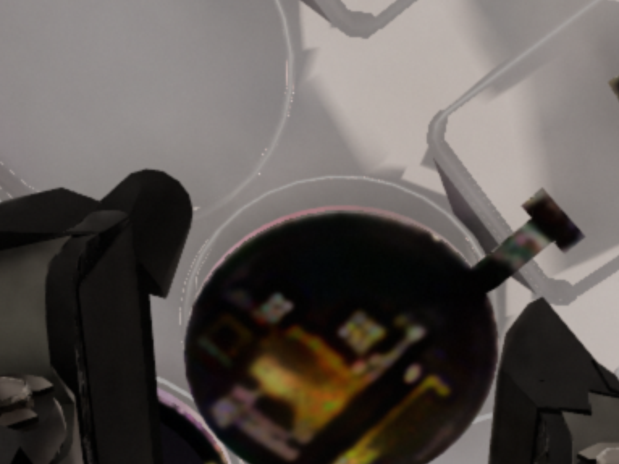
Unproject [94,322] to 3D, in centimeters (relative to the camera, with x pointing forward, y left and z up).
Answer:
(9.6, 2.2, -0.9)

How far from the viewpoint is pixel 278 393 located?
134 millimetres

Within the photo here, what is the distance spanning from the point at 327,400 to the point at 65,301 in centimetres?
5.5

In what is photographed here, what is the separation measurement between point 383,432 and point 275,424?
16 mm

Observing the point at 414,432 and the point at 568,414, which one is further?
the point at 414,432

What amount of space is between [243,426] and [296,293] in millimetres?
23

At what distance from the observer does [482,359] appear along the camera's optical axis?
0.133 m

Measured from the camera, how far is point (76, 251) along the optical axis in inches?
3.76

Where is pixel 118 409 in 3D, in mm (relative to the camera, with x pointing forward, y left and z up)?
(104, 22, -20)

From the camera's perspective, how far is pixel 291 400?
13.4cm

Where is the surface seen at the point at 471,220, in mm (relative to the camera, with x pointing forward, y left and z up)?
(142, -25, 2)

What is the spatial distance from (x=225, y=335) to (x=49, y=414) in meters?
0.053

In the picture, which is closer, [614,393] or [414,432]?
[614,393]

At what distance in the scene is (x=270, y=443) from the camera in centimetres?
13.7

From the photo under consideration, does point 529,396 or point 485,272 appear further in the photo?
point 485,272

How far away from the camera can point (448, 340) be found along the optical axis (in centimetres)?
13.1

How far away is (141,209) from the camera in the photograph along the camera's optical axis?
106 mm

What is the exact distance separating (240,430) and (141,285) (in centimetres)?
3.7

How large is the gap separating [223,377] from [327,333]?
1.6cm

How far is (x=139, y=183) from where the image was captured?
107 millimetres

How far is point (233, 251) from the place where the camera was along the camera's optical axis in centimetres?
12.6
